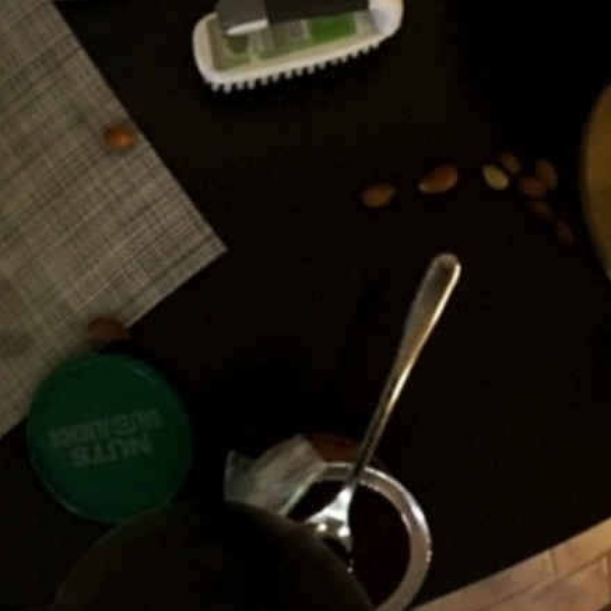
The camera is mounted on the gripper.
<question>Report the point-to-point distance between the silver spoon located at 425,305 and the surface at 305,263. Answer in a sentence.</question>
<answer>The estimated distance from the surface at 305,263 to the silver spoon located at 425,305 is 8.5 cm.</answer>
<question>How far is the surface at 287,344 to the green round plastic lid located at 129,466? Answer in a sentence.</question>
<answer>The 3D distance between the surface at 287,344 and the green round plastic lid located at 129,466 comes to 10.2 cm.</answer>
<question>Is the surface at 305,263 more in the foreground than the silver spoon located at 425,305? True or false?</question>
<answer>false</answer>
<question>need distance the surface at 382,313 to the surface at 485,70
Answer in a sentence.</question>
<answer>The actual distance between the surface at 382,313 and the surface at 485,70 is close to 15.3 cm.</answer>
